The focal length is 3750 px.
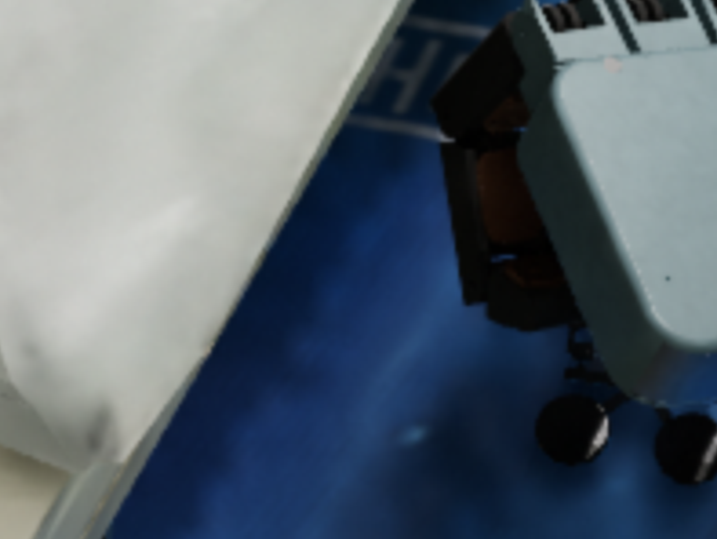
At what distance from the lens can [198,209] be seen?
2.526 feet

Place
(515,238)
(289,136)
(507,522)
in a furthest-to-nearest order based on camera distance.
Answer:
(507,522) → (515,238) → (289,136)

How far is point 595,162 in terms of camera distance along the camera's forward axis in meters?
0.95

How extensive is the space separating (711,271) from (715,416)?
19.2 cm

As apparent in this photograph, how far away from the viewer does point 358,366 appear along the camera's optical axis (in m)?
1.14

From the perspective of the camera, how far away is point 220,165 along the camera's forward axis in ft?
2.54

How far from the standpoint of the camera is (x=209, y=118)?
77.5 centimetres

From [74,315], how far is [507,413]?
39.0 cm

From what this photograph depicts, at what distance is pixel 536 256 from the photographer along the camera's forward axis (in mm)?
1020

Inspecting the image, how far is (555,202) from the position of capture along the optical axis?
96.3 cm

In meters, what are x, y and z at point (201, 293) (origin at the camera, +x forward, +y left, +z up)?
(0.767, 0.032, -0.005)

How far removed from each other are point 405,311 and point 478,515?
0.07 m

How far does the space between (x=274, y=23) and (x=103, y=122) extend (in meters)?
0.04

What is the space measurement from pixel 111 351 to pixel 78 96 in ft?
0.18

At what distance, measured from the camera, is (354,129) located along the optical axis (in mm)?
1176

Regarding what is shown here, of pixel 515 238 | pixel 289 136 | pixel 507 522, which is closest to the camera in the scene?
pixel 289 136

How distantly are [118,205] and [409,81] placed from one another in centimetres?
42.3

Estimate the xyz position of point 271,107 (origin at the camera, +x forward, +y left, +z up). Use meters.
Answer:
(0.779, 0.018, 0.034)

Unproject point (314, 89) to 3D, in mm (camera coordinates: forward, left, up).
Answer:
(783, 9, 38)

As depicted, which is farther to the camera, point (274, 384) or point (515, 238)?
point (274, 384)

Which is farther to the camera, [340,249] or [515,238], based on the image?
[340,249]

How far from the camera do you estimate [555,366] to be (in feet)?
3.73

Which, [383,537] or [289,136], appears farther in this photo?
[383,537]
